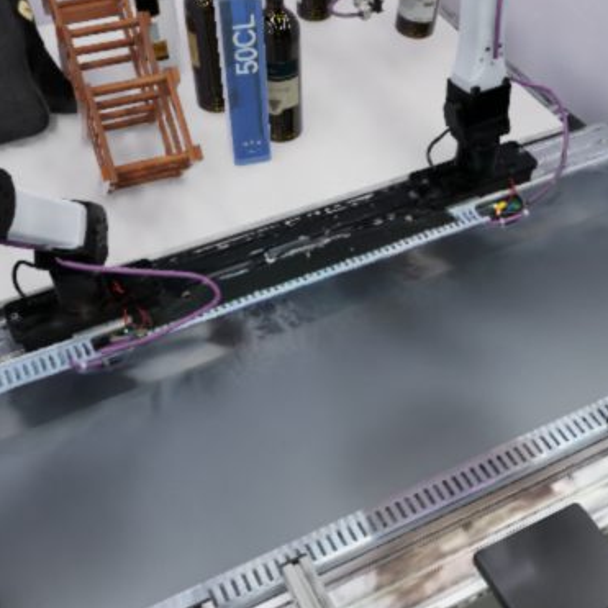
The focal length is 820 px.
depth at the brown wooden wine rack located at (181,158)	107.5 centimeters
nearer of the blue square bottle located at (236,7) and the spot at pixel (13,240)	the spot at pixel (13,240)
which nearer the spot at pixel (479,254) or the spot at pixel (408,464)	the spot at pixel (408,464)
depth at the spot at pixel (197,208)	124.7 centimeters
